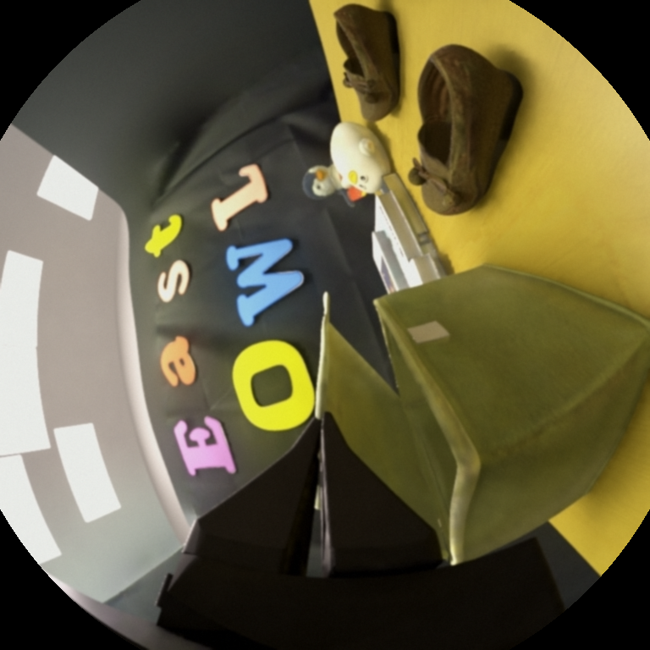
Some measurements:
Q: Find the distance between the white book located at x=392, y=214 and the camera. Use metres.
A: 0.479 m
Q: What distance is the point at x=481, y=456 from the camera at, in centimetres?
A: 8.4 cm
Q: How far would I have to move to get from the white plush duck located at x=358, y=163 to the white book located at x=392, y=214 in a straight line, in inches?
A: 5.9 in
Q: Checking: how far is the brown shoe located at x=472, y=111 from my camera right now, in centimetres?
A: 11.3 cm
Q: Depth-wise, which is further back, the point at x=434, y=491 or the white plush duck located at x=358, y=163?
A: the white plush duck located at x=358, y=163
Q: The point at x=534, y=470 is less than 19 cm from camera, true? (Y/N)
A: Y
